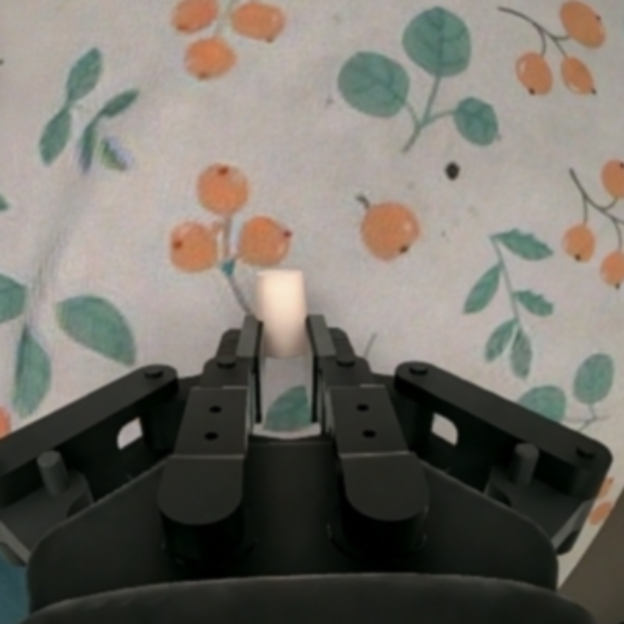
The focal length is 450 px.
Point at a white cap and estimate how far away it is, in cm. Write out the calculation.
Position in the image: (282, 302)
Opposite edges: (281, 270), (281, 358)
Apparent size = 358 − 270 = 88 px
Real size ≈ 2.9 cm
Distance = focal length × real size / apparent size = 450 × 2.9 / 88 = 14.8 cm
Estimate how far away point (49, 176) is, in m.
0.182
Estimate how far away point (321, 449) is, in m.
0.081
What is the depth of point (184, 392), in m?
0.110
